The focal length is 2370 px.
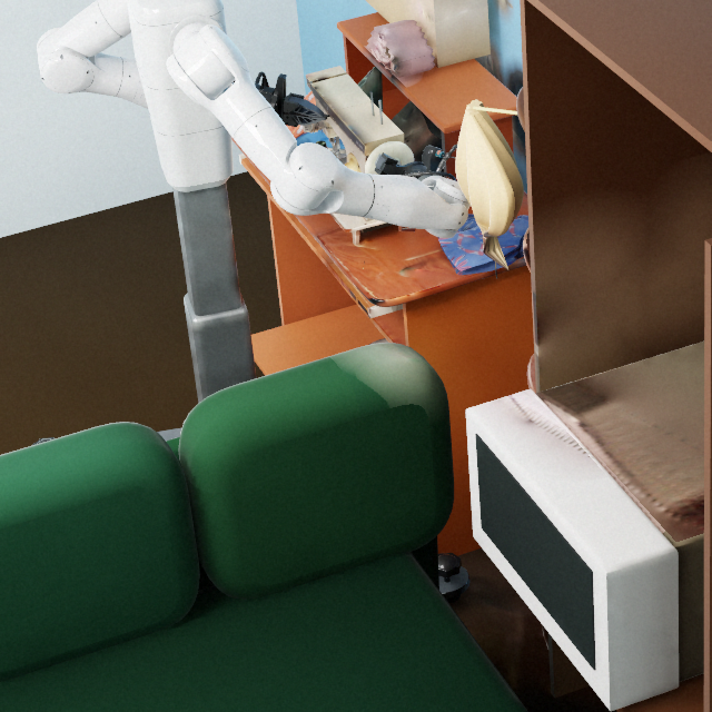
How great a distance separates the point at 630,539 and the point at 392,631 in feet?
2.183

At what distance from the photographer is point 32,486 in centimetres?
416.4

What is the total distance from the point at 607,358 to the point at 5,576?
45.98 inches

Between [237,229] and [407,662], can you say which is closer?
[407,662]

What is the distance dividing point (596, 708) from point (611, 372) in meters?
0.806

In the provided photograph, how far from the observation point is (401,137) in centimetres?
476.6

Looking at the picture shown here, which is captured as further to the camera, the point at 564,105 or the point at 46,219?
the point at 46,219

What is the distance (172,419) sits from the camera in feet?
18.656

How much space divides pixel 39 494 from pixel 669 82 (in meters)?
1.354

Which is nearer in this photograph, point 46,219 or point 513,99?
point 513,99

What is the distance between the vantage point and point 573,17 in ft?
12.460

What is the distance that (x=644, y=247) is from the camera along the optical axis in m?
4.275

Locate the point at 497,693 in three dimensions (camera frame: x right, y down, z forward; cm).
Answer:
(25.1, 59.8, 419.0)

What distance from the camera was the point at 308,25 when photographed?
645.0 centimetres

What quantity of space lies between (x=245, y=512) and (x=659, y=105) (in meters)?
1.229

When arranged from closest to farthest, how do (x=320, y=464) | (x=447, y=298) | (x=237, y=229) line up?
(x=320, y=464) → (x=447, y=298) → (x=237, y=229)

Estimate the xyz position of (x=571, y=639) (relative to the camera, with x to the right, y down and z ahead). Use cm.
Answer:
(36.6, 48.1, 401.8)

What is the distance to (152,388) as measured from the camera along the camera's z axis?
580.7 centimetres

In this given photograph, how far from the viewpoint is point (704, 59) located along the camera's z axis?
143.20 inches

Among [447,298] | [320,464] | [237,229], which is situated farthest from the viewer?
[237,229]

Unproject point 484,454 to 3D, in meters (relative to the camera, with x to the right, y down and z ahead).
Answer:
(0.227, 0.174, 4.175)

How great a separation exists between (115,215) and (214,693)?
8.332 feet

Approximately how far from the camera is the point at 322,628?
4.380 metres
